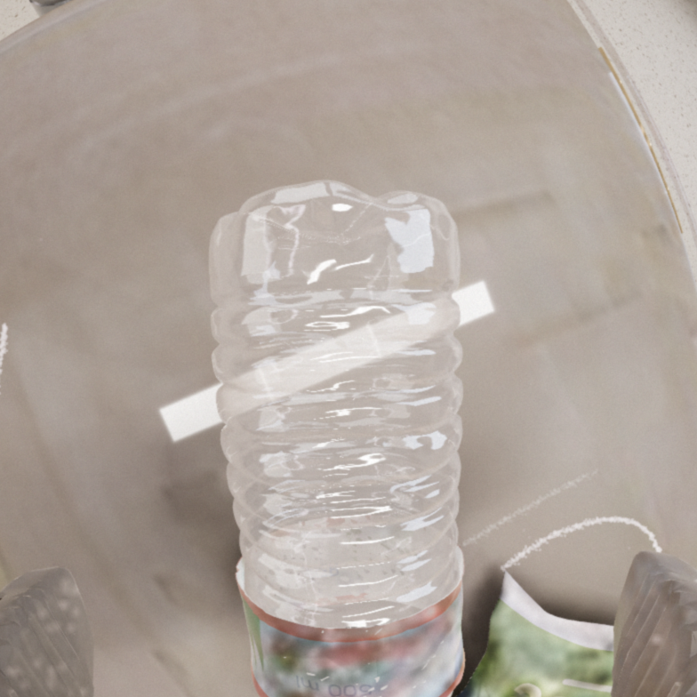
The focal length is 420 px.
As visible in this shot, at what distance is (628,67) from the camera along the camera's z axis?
116.8cm

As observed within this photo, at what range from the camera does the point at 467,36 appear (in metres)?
0.147

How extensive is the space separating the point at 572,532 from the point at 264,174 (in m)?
0.194

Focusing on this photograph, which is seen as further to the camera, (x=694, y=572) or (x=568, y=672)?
(x=568, y=672)

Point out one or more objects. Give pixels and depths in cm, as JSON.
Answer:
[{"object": "clear water bottle", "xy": [342, 333], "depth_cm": 7.7}]

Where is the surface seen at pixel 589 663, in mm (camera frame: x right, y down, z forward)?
(106, 141, 129)

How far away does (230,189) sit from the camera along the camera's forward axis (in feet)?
0.439

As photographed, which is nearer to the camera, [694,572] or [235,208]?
[694,572]

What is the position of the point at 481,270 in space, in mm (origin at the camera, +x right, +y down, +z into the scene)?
(49, -29, 149)

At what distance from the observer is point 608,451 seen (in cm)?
16.1

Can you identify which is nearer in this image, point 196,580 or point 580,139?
point 196,580

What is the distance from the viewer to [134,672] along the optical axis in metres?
0.129

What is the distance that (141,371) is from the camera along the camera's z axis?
130 millimetres

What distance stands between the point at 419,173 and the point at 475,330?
61 mm

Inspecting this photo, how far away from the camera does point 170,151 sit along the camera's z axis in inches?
5.11

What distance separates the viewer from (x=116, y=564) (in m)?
0.129

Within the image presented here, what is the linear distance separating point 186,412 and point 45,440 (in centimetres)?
5.8

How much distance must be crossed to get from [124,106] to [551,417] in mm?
207
